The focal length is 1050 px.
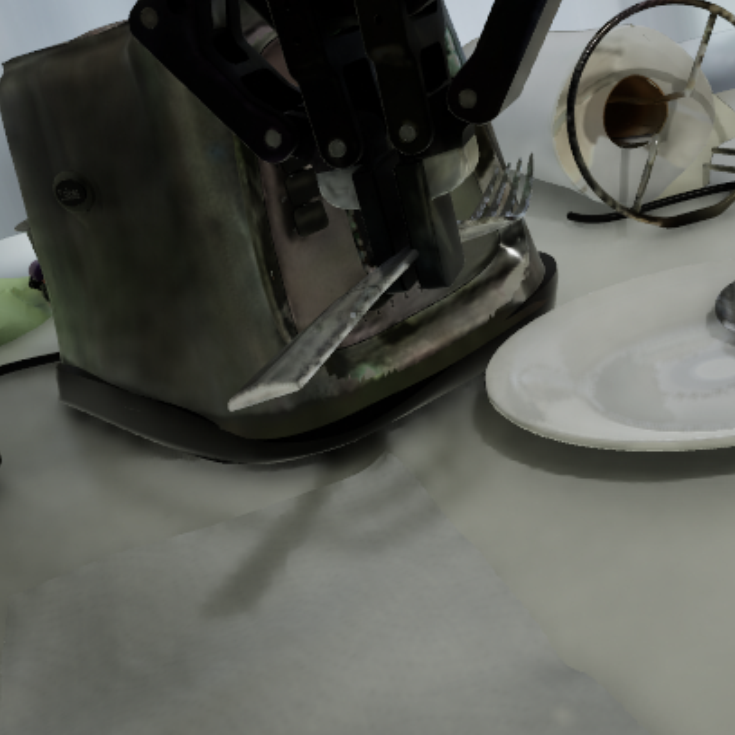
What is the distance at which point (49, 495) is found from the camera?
0.47 meters

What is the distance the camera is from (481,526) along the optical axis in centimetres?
34.4

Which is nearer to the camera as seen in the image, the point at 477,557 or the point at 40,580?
the point at 477,557

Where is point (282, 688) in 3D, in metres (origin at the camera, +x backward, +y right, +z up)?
(-0.279, -0.022, -0.083)

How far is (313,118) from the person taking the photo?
27.7cm

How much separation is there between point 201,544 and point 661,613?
16.9 centimetres

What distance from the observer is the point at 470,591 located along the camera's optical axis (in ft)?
1.01

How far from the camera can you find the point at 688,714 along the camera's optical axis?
243mm

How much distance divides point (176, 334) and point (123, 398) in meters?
0.07

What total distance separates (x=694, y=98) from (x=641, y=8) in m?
0.10

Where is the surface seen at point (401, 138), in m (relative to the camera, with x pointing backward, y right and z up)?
(-0.271, 0.009, 0.060)

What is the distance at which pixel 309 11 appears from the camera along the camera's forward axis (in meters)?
0.26

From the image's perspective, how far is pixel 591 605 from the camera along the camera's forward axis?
290 mm

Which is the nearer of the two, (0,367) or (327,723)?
(327,723)

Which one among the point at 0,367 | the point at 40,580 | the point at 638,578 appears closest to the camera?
the point at 638,578

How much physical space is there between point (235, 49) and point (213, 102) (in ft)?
0.07

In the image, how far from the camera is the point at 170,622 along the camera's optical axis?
1.105 ft
